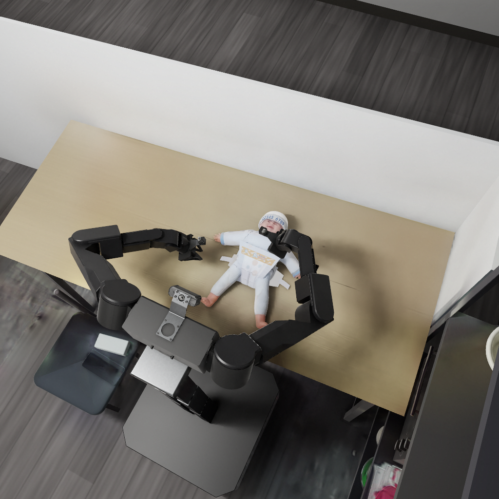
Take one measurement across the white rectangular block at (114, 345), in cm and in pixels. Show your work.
Actual size ≈ 15.9 cm
Opposite edges: (96, 340), (128, 349)
Size in pixels = sqrt((128 - 96)^2 + (349 - 340)^2) = 33 px
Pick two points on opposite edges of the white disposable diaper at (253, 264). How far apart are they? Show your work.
Actual size ≈ 17.1 cm
Opposite edges: (245, 284), (260, 248)
Size in pixels = sqrt((260 - 245)^2 + (284 - 248)^2) = 39 px
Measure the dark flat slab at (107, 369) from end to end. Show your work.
Actual size ≈ 19.8 cm
Opposite edges: (86, 356), (120, 377)
Size in pixels = sqrt((120 - 86)^2 + (377 - 356)^2) = 40 px
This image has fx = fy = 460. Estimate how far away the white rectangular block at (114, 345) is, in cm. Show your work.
Depth = focal length * actual size / size in pixels = 460 * 15.9 / 33 = 221.6 cm
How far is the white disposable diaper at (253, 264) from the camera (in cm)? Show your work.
Depth = focal length * actual size / size in pixels = 460 * 17.1 / 39 = 201.7 cm
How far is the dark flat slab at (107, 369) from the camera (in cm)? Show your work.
Depth = focal length * actual size / size in pixels = 460 * 19.8 / 40 = 227.7 cm
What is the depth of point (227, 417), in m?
2.199
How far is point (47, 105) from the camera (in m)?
2.387
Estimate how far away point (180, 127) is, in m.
2.118
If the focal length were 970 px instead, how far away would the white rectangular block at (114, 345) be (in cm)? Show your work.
Depth = focal length * actual size / size in pixels = 970 * 15.9 / 33 = 467.4 cm
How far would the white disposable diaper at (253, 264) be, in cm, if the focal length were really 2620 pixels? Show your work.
Depth = focal length * actual size / size in pixels = 2620 * 17.1 / 39 = 1148.8 cm
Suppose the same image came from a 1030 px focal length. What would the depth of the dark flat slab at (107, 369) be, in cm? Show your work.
Depth = focal length * actual size / size in pixels = 1030 * 19.8 / 40 = 509.9 cm
